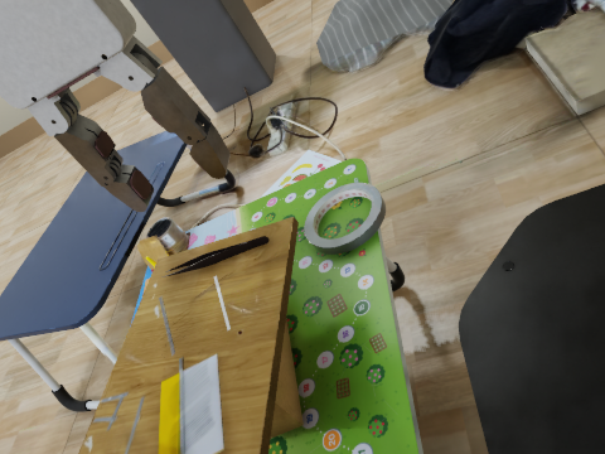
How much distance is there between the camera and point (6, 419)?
126.6 centimetres

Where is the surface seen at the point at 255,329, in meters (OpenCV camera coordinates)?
(-0.043, 0.094, 0.442)

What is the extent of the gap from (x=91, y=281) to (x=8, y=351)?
0.782 meters

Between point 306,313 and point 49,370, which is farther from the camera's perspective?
point 49,370

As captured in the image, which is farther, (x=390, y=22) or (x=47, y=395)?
(x=390, y=22)

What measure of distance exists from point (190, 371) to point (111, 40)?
12.11 inches

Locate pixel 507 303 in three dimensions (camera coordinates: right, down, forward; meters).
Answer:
(0.214, 0.080, 0.500)

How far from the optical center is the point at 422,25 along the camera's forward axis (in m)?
1.505

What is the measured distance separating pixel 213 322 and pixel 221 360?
0.050 meters

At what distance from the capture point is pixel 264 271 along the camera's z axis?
49.3 cm

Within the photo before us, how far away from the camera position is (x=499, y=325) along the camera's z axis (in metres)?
0.488

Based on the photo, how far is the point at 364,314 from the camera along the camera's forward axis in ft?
1.749

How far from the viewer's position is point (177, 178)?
5.595 feet

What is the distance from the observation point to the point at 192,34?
170.1 cm

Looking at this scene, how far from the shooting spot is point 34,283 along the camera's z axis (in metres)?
1.081

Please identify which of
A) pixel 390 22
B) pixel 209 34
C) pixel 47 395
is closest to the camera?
pixel 47 395

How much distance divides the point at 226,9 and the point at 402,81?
0.694 meters
